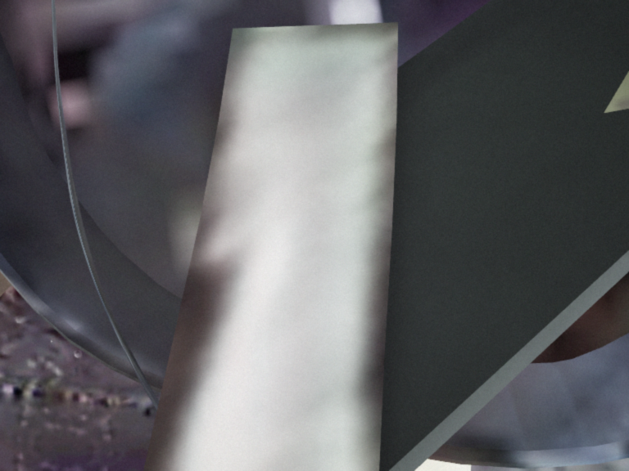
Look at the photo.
For my depth test, please say which of the small wooden block at pixel (312, 369) and pixel (588, 356) is the farther object. Reply in plain English.

For the small wooden block at pixel (312, 369) versus pixel (588, 356), the deeper object is pixel (588, 356).

For my depth test, please say which of pixel (16, 246) and pixel (528, 352) is the farther object. Reply in plain English.

For pixel (16, 246) versus pixel (528, 352), the deeper object is pixel (16, 246).

For my depth test, please say which of pixel (136, 232) and pixel (441, 116) is the farther object. Reply in plain English.

For pixel (136, 232) versus pixel (441, 116), the deeper object is pixel (136, 232).

